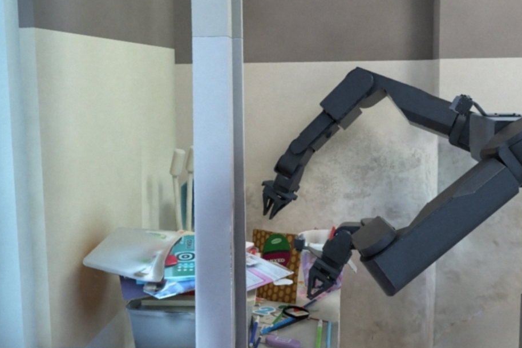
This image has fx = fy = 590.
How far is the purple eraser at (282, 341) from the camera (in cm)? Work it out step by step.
True span ≈ 8.3 cm
Edge pixels: (265, 338), (301, 346)
Span in the image = √((301 - 265)² + (346 - 338)²) = 37 px
Depth = focal length · true span / span in the image = 590 · 8.3 / 37 = 132.4 cm
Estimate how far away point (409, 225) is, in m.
1.15
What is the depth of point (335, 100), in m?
1.70
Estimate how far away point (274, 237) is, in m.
1.59
